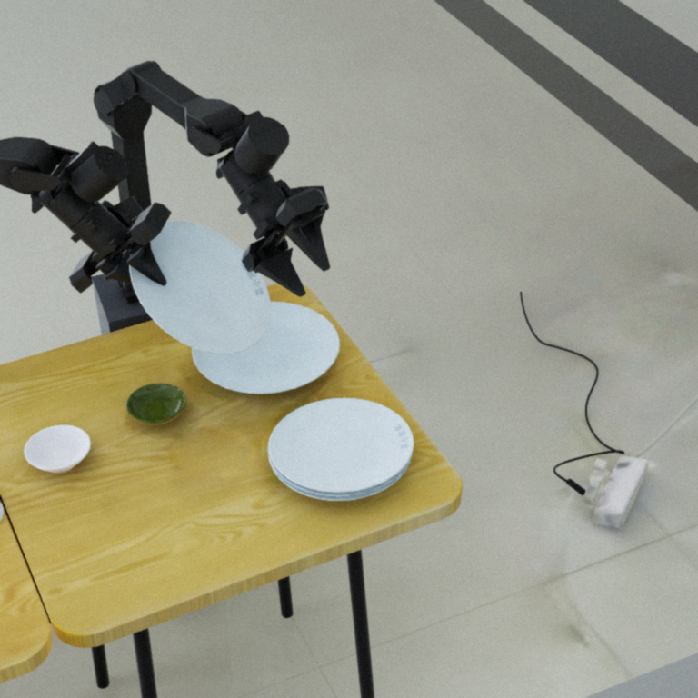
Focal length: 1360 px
<question>Of the upright white bowl at (72,442) and the white power strip at (622,484), which has the smaller depth?</question>
<answer>the upright white bowl</answer>
<question>How far should the jaws open to grab the upright white bowl at (72,442) in metres? A rough figure will do.</question>
<answer>approximately 0.1 metres</answer>
<question>What's the depth of the upright green bowl at (155,406) in this frame in metres? A rough figure will do.</question>
<answer>approximately 2.1 metres</answer>
<question>What's the straight distance from the white power strip at (622,484) over to the upright white bowl at (72,442) in metres? A rough figure will do.</question>
<answer>approximately 1.3 metres</answer>
